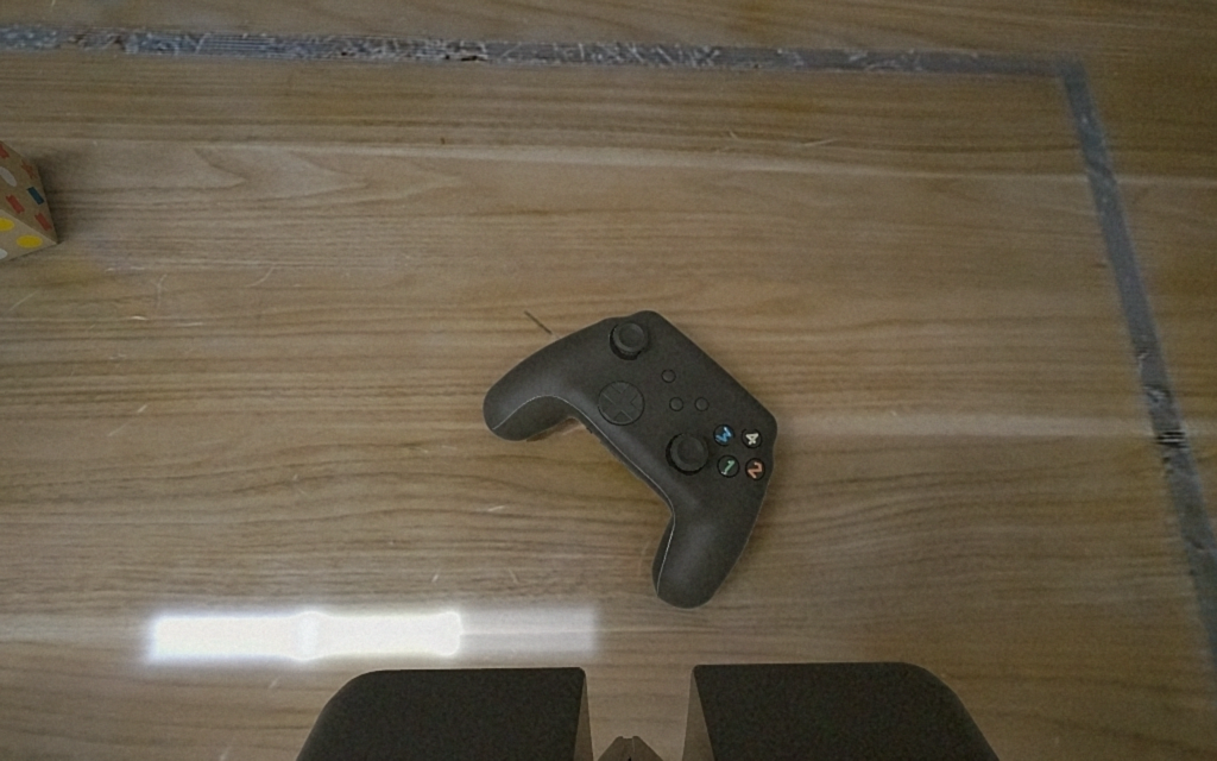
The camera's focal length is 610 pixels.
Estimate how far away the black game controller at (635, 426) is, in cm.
30.4
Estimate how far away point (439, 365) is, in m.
0.352
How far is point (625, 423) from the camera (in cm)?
30.1
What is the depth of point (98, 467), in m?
0.324
